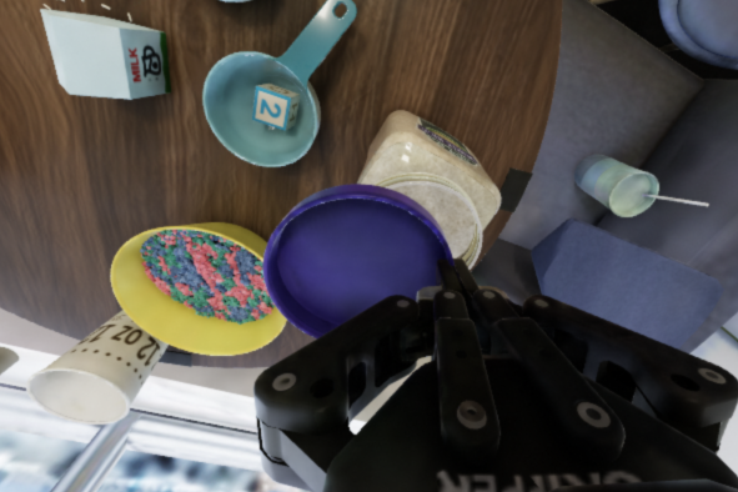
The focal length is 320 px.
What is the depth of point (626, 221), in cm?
110.0
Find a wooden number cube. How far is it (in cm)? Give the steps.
Pixel: (275, 103)
Edge pixels: (268, 126), (281, 87)
Span in pixels = sqrt((281 - 268)**2 + (126 - 87)**2) = 41 px
True span ~ 3.9 cm
Distance = focal length * true span / span in pixels = 320 * 3.9 / 41 = 30.4 cm
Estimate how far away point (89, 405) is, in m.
0.348
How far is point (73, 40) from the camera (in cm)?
22.0
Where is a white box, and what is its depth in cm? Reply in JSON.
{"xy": [91, 50], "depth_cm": 22.9}
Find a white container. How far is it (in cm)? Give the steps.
Pixel: (71, 395)
Edge pixels: (78, 342), (128, 412)
Span in pixels = sqrt((128 - 78)**2 + (412 - 342)**2) = 86 px
True span ~ 8.9 cm
Distance = focal length * true span / span in pixels = 320 * 8.9 / 86 = 33.1 cm
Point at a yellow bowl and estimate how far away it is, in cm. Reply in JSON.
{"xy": [230, 340], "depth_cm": 38.9}
